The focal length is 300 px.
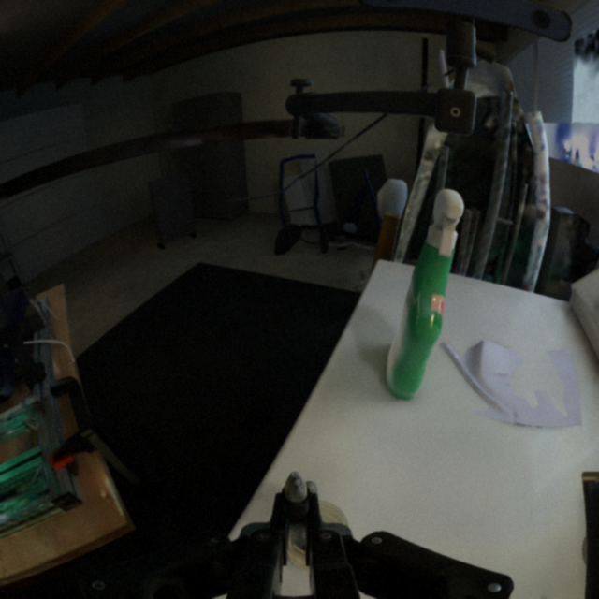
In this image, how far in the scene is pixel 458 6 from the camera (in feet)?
0.396

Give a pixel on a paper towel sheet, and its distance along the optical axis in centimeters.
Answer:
[488,360], 38.9 centimeters

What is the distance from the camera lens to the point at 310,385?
157.2cm

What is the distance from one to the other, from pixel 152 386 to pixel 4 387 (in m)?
1.282

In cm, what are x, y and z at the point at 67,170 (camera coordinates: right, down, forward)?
(-29.5, -16.4, 27.2)

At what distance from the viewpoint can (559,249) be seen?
0.844 metres

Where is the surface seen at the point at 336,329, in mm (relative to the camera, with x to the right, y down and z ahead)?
(246, 203, 1964)

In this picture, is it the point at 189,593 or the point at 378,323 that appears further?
the point at 378,323

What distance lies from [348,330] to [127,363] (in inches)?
68.66

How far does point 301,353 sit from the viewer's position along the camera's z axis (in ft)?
5.856

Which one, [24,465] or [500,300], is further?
[500,300]

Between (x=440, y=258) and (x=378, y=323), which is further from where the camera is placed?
(x=378, y=323)

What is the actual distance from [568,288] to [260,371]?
162.9 centimetres

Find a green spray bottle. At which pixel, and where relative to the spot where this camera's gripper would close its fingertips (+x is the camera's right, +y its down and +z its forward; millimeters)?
(419, 349), offset (138, -51, 188)

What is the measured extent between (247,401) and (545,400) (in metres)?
1.380

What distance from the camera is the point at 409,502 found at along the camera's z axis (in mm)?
245

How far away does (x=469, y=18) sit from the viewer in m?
0.130

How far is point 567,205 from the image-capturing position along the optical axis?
103.4 centimetres

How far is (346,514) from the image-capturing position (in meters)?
0.240
